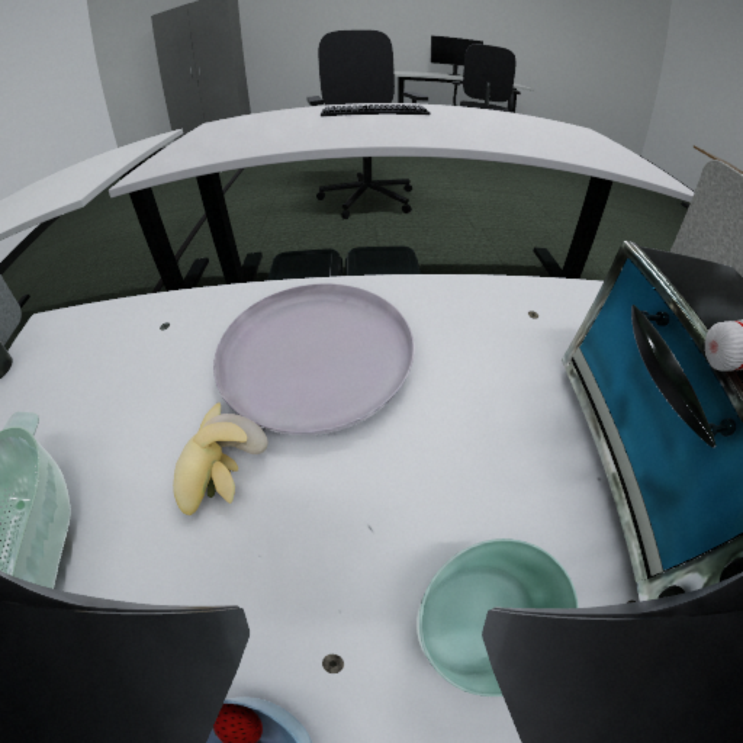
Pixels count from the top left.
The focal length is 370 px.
1. Between the light purple round plate near (293, 343) and the surface at (421, 504), which sits closer to the tool tip?
The surface at (421, 504)
2. how much do i slide the jaws over and up or down so they're lined up on the surface at (642, 305)
Roughly is fine.
11 in right / 4 in up
3. Tell me the distance from the camera to the surface at (642, 305). Roughly is fine.
12 in
4. Tell me which way, left or right, the TCP should go for the surface at (692, 491).
Right
5. Work out how far the surface at (692, 491) is from the camera's viewpoint. Roughly is fine.
8 in
